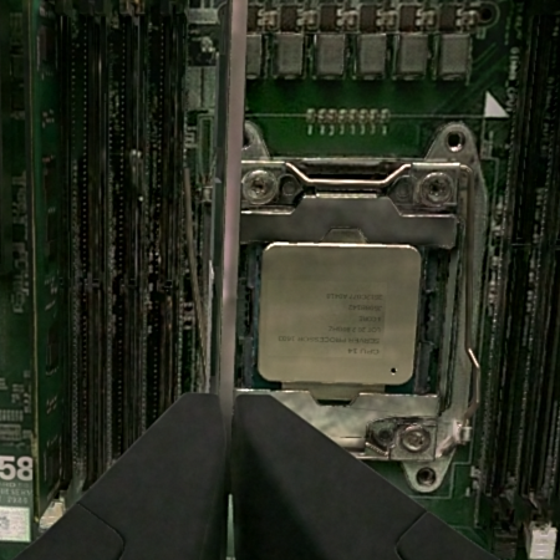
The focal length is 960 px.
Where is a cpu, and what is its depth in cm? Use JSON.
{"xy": [332, 314], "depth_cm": 26.2}
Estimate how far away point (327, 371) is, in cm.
26.6
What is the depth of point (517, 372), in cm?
27.0
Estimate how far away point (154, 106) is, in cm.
26.2
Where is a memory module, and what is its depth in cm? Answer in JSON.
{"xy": [45, 319], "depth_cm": 25.5}
